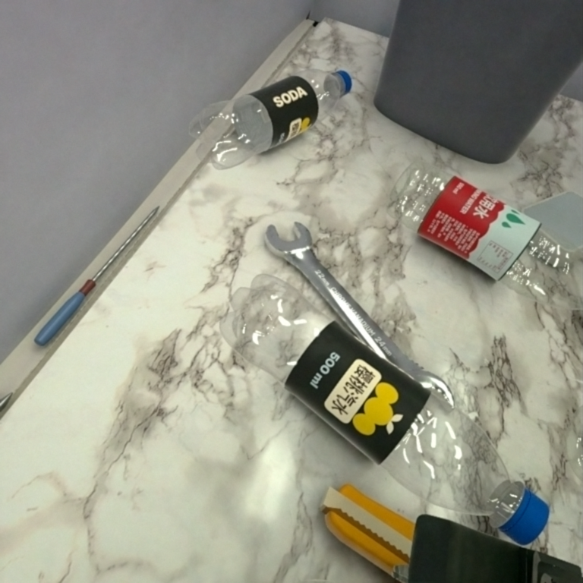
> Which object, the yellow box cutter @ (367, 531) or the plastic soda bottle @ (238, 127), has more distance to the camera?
The plastic soda bottle.
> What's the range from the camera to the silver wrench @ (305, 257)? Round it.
~41 cm.
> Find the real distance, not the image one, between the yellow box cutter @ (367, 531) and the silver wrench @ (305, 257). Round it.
~22 cm.
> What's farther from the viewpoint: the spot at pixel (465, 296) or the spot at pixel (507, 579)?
The spot at pixel (465, 296).
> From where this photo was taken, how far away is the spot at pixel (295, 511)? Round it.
~28 cm.
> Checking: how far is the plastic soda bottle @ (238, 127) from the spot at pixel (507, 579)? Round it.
~40 cm.
